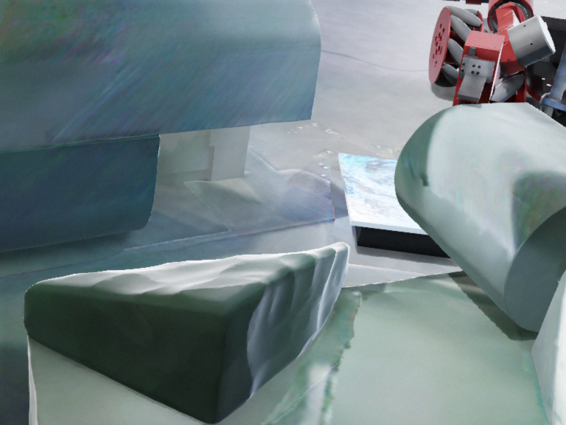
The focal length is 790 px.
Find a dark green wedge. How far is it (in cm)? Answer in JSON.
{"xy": [161, 313], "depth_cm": 58.7}
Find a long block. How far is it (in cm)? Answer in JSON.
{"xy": [65, 192], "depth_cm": 92.7}
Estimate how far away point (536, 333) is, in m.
0.79
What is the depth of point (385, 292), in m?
0.82
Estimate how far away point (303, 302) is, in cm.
66.5
